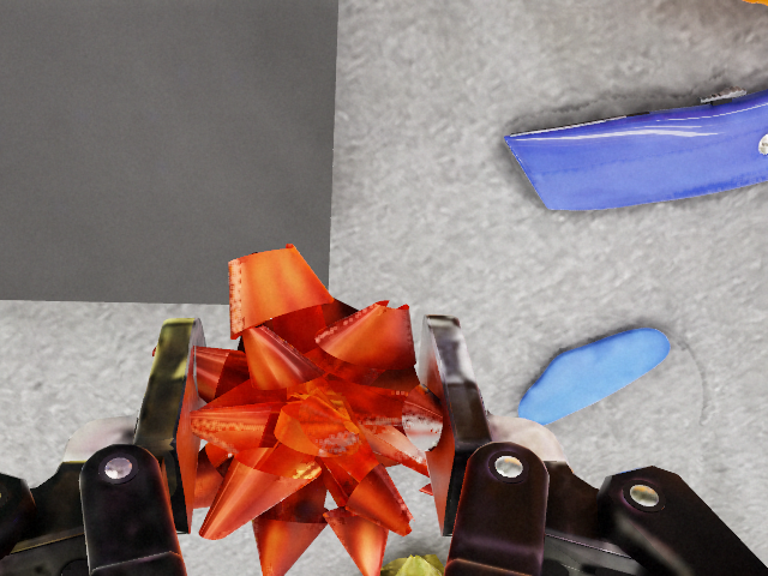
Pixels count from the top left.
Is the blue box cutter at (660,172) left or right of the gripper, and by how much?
Right: 117 mm.
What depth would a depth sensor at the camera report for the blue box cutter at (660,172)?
~276 mm.
